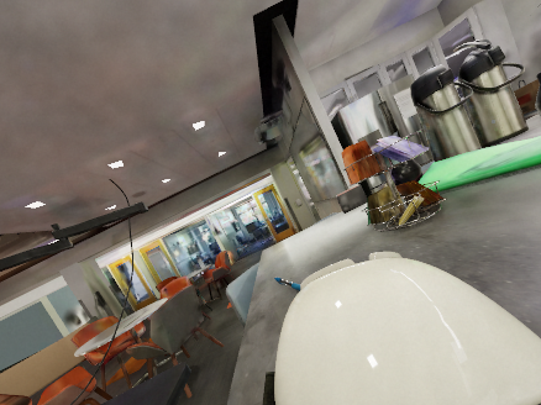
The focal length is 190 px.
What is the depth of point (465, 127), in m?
0.74
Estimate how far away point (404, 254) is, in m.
0.31
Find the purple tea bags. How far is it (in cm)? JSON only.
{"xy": [402, 146], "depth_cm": 39.2}
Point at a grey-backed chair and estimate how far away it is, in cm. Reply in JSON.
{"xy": [163, 315], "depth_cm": 170.6}
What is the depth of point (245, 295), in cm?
96.6
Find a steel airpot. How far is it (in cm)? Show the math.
Pixel: (489, 104)
Endpoints: (480, 39), (512, 138)
Span in pixels = sqrt((512 - 480)^2 + (138 - 39)^2) = 104 px
Physical span: about 39.2 cm
Distance from the camera = focal length * physical span / span in pixels = 190 * 39.2 / 104 = 71.6 cm
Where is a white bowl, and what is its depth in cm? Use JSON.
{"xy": [425, 369], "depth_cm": 6.0}
